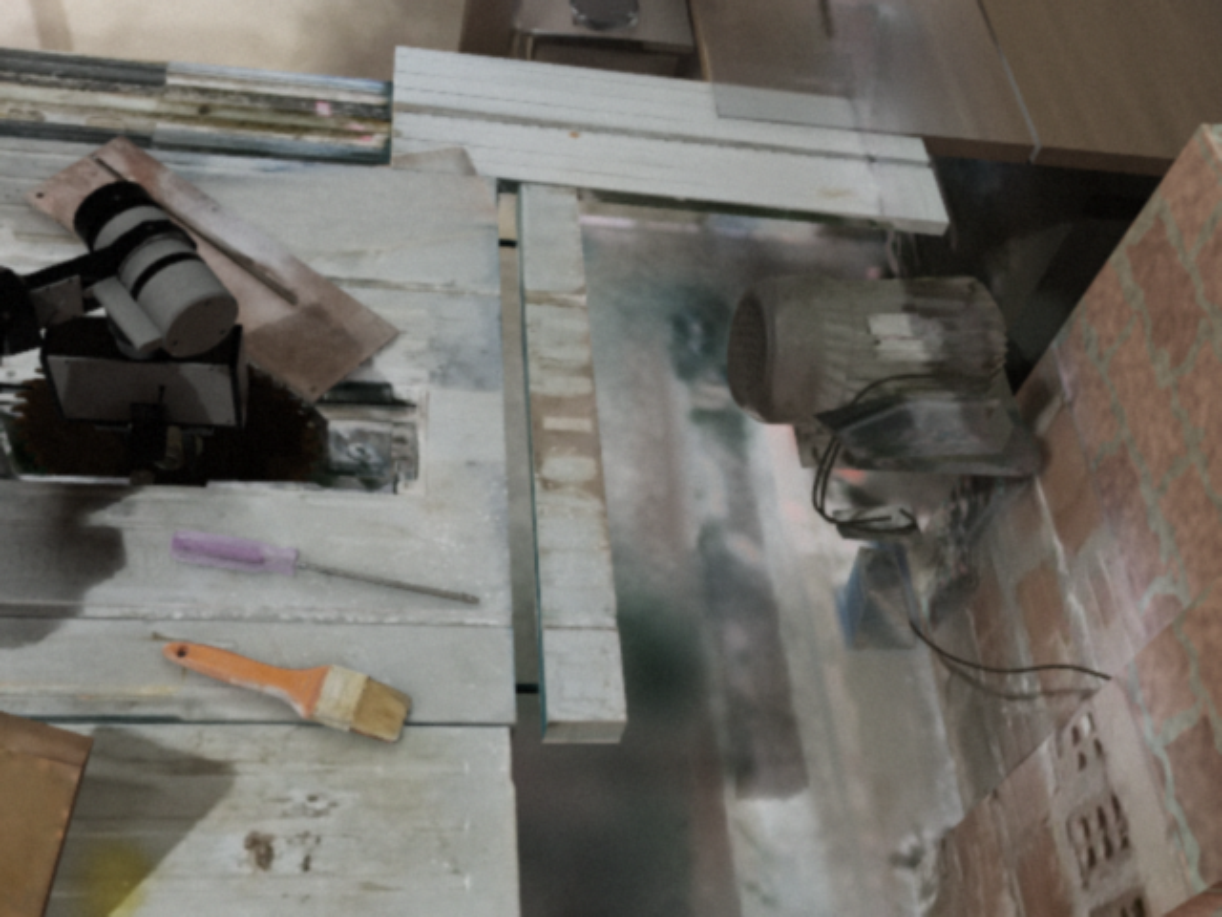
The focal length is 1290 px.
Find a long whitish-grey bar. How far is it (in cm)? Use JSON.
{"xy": [568, 682], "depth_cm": 99.9}
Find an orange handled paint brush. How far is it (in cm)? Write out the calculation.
Position in the image: (323, 694)
Opposite edges: (164, 645), (406, 718)
Apparent size = sqrt((406 - 164)^2 + (718 - 645)^2) = 253 px
Physical size ≈ 18.6 cm
Distance from the camera = focal length * physical size / apparent size = 1290 * 18.6 / 253 = 94.8 cm
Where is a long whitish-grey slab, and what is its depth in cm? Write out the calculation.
Position in the image: (505, 117)
Opposite edges: (393, 112), (933, 175)
Apparent size = sqrt((933 - 393)^2 + (175 - 112)^2) = 544 px
Physical size ≈ 61.1 cm
Distance from the camera = focal length * physical size / apparent size = 1290 * 61.1 / 544 = 144.9 cm
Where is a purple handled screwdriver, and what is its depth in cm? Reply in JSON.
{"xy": [191, 549], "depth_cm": 99.1}
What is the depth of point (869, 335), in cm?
156.5
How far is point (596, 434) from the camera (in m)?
1.16
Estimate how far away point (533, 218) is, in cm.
131.7
